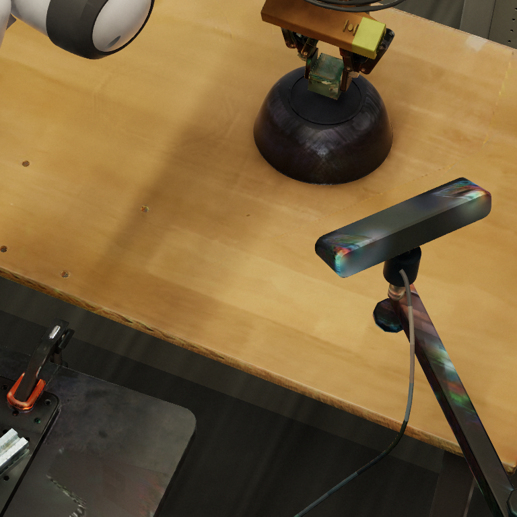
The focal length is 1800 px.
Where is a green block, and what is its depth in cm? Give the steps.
Pixel: (323, 73)
Edge pixels: (321, 94), (334, 56)
Size in pixels = √((334 - 321)² + (94 - 56)²) = 40 px
True size ≈ 4.7 cm
Distance = focal length × true size / size in pixels = 1800 × 4.7 / 40 = 211.5 cm
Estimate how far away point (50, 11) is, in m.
1.49
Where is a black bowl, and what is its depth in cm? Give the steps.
Pixel: (301, 123)
Edge pixels: (255, 117), (393, 137)
Size in pixels = √((393 - 255)² + (137 - 117)²) = 139 px
True size ≈ 16.8 cm
Distance = focal length × true size / size in pixels = 1800 × 16.8 / 139 = 217.6 cm
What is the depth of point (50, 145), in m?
2.17
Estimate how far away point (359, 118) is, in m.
2.14
